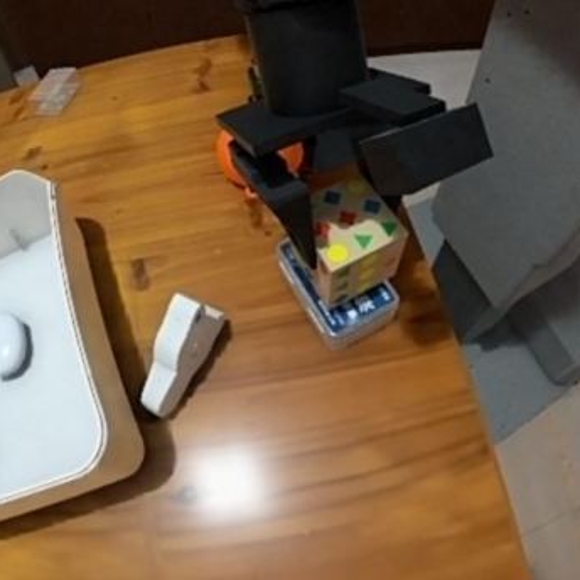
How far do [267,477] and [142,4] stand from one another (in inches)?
55.25

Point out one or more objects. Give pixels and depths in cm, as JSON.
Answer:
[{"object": "clear plastic box", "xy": [53, 88], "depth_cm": 44.9}, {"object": "patterned cube", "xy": [361, 226], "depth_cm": 26.0}, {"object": "white oval earbud case", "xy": [5, 351], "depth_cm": 30.1}]

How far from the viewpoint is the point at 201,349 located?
310mm

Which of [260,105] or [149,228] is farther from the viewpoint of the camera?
[149,228]

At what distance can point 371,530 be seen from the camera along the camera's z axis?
10.44 inches

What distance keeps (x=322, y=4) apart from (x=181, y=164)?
0.28 meters

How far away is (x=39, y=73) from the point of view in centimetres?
123.3

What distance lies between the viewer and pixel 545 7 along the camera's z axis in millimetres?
251

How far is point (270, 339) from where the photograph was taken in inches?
13.02

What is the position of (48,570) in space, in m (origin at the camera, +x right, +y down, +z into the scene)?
(-0.182, 0.214, 0.251)

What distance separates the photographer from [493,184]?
424 mm

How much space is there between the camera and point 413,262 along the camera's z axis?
35.5 centimetres

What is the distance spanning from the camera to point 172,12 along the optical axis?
3.897 feet

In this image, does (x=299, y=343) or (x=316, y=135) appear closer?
(x=316, y=135)

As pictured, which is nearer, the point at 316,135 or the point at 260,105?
the point at 316,135

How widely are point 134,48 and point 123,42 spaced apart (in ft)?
0.14

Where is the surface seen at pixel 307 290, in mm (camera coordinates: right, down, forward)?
(13, 1, 313)

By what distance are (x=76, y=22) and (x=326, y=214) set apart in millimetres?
1371
